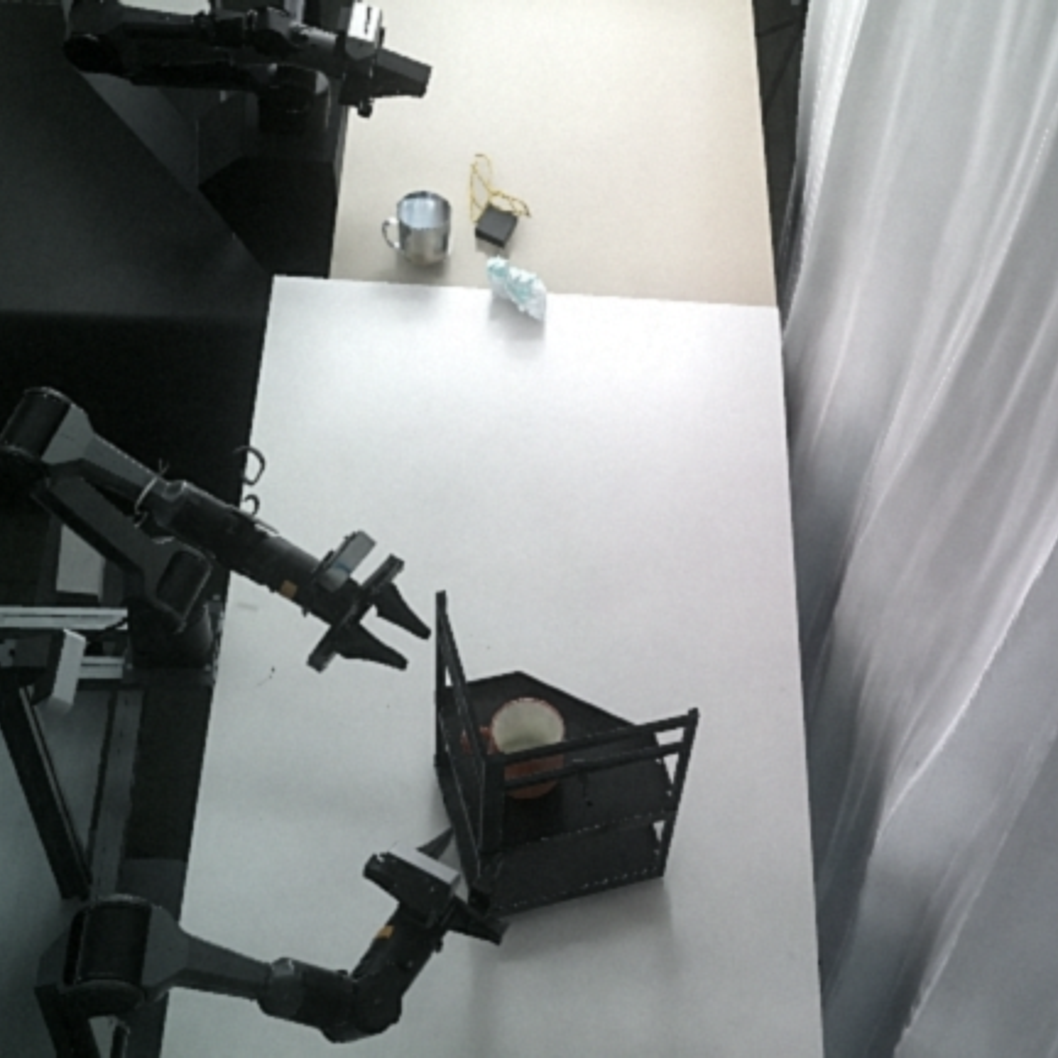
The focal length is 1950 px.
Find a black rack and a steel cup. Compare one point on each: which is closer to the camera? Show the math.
Black rack: at (586, 846), depth ~ 237.0 cm
Steel cup: at (420, 236), depth ~ 283.9 cm
Depths: 237.0 < 283.9
Closer: black rack
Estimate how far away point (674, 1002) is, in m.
2.287
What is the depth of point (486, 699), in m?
2.291
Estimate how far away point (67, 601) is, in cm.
263.5
